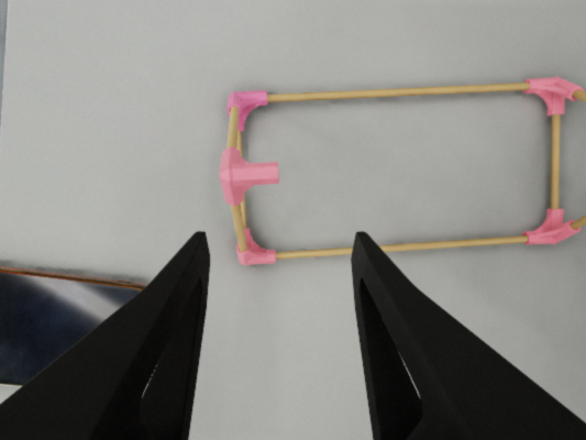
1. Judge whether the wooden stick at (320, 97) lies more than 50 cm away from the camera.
No.
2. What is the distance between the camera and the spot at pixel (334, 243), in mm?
Roughly 256 mm.
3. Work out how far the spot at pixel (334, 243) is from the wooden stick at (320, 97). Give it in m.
roughly 0.096 m
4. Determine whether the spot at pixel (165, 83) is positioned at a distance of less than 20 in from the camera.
Yes.
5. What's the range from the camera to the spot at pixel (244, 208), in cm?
Around 24.1 cm.
